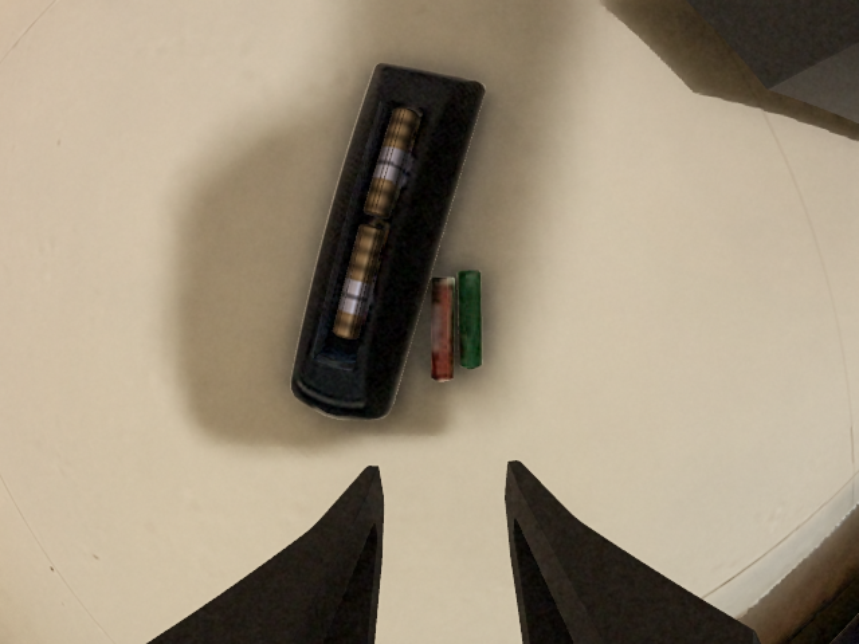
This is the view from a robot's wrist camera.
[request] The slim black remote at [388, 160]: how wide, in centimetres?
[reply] About 4.9 centimetres
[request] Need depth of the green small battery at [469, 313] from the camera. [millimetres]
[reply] About 182 millimetres
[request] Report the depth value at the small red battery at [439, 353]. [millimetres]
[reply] About 184 millimetres
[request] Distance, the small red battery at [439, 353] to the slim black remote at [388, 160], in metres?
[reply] About 0.084 metres
